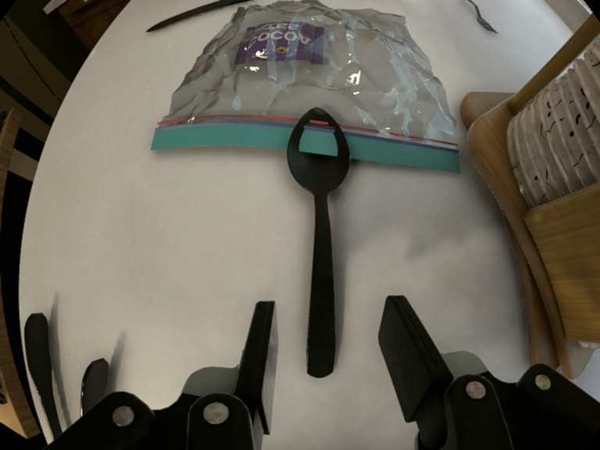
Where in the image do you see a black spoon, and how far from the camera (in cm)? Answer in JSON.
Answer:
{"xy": [310, 169], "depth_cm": 12.5}

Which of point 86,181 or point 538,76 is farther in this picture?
point 86,181

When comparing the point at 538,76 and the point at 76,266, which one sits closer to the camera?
the point at 538,76

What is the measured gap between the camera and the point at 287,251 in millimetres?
121

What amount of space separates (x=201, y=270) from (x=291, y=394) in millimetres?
78

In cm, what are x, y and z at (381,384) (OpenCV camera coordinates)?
(4.2, 8.3, 10.6)

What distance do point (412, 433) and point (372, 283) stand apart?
0.099 metres

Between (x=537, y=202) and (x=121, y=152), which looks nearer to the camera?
(x=537, y=202)

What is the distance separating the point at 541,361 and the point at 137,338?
0.840ft

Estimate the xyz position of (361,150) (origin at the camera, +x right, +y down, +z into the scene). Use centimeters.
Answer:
(3.3, -4.0, 12.6)

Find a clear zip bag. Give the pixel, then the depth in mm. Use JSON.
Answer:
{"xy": [273, 74], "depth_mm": 122}

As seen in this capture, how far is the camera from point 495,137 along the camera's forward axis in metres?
0.109

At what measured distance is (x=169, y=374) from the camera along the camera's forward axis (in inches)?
4.20

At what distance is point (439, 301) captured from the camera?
114 mm

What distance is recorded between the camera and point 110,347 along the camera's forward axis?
10.9 centimetres

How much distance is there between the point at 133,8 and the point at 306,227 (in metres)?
0.362

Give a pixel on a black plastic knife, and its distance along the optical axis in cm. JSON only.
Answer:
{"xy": [173, 19], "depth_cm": 16.2}

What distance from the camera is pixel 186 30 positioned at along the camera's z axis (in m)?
0.160

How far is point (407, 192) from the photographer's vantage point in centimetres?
12.7

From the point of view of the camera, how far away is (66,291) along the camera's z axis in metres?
0.115
